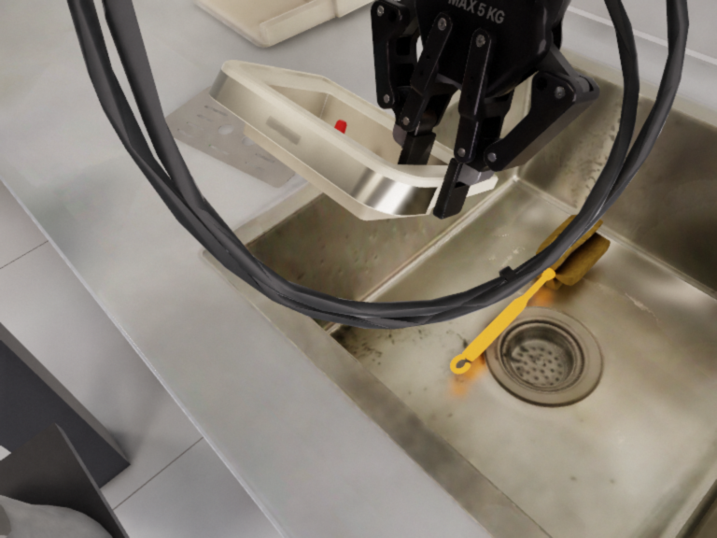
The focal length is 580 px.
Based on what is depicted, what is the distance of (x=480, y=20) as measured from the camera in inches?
11.33

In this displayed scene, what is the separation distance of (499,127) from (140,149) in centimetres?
22.5

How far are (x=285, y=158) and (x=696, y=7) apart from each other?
1.465 feet

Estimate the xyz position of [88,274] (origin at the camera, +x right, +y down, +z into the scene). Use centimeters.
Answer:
(-21.5, 0.4, 46.3)

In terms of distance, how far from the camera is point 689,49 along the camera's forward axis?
1.913 feet

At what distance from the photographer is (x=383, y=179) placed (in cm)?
31.1

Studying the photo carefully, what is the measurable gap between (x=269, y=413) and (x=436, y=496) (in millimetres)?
116

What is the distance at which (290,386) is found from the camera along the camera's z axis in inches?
15.19

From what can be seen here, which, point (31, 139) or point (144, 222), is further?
point (31, 139)

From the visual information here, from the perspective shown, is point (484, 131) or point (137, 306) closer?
point (484, 131)

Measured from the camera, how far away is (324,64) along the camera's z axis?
0.624 meters

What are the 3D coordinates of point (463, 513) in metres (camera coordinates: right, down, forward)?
(0.059, 0.138, 0.327)

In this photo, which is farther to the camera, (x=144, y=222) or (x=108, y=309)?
(x=144, y=222)

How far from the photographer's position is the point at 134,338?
42.0 centimetres

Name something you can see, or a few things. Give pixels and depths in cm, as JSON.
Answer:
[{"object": "sink drain strainer", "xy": [533, 359], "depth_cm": 59.8}, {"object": "yellow sponge brush", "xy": [571, 267], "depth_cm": 60.2}, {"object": "drip tray", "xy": [302, 119], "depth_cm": 34.3}]

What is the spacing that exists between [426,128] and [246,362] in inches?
7.74

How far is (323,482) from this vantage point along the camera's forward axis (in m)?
0.344

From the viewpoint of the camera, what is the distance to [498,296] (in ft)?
0.656
